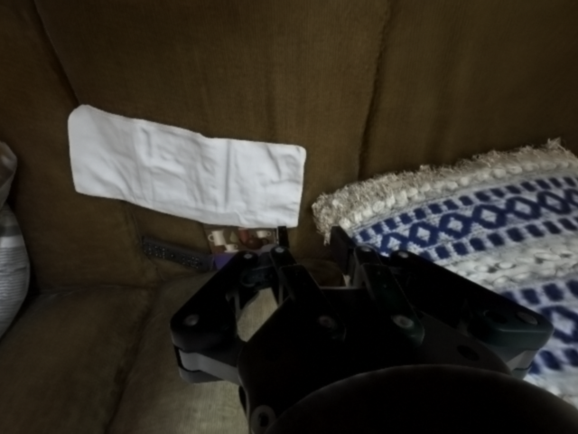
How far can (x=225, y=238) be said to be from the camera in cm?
46.1

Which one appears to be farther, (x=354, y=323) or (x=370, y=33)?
(x=370, y=33)

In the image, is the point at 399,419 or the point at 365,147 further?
the point at 365,147

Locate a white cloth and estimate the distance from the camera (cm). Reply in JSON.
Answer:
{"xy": [240, 193], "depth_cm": 40.2}

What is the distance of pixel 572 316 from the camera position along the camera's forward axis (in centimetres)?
28.2

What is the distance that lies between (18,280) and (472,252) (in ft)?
2.882

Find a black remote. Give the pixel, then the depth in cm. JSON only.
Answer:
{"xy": [170, 254], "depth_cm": 46.1}

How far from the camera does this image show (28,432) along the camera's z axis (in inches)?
11.82

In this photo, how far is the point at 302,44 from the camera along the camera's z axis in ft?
1.025

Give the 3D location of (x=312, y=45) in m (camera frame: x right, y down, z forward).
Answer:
(0.029, -0.258, 0.316)

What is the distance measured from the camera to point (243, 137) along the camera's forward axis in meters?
0.368

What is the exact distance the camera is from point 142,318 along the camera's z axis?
0.455 m

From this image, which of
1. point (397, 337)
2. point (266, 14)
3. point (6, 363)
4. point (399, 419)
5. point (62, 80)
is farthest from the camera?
point (6, 363)

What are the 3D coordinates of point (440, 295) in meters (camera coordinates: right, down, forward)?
(0.068, 0.036, 0.106)

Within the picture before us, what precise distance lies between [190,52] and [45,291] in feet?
2.470

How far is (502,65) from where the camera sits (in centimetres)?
35.5

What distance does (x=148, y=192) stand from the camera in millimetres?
396

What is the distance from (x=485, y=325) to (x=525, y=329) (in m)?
0.011

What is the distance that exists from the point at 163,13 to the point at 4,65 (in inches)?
11.50
